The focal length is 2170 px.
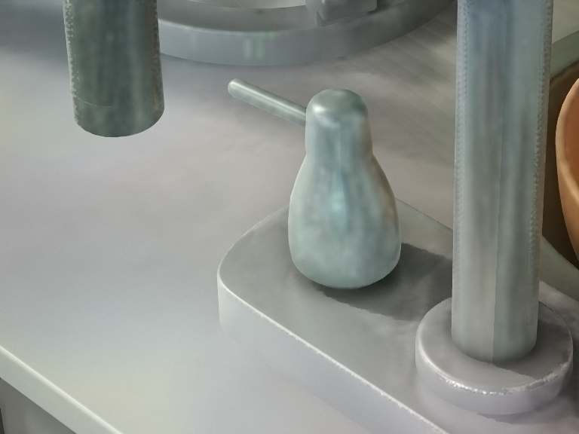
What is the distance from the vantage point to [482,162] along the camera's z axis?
0.463 meters

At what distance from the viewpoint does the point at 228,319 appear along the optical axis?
1.766ft

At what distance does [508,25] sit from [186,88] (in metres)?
0.200

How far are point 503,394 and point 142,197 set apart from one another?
0.454 ft

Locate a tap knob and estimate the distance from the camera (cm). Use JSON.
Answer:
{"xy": [353, 199], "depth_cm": 51.4}

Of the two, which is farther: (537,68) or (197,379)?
(197,379)

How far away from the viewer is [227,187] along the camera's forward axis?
0.589 meters

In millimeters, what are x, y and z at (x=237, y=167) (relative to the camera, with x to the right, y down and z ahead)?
(-14, -14, 596)

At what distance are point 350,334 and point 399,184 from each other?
3.16 inches

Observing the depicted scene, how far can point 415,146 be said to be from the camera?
60.0cm

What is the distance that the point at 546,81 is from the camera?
0.454 m

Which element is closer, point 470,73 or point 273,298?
point 470,73

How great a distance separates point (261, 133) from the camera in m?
0.608

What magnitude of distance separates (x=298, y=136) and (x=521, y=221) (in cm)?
14.4

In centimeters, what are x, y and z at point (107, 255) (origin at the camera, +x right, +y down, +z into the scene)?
(-4.8, 1.0, 56.9)

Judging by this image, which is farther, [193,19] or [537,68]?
[193,19]

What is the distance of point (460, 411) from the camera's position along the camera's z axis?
1.628 ft

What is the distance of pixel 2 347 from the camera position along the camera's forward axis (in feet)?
1.780

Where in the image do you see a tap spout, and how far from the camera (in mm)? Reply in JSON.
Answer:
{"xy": [505, 293], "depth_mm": 484}
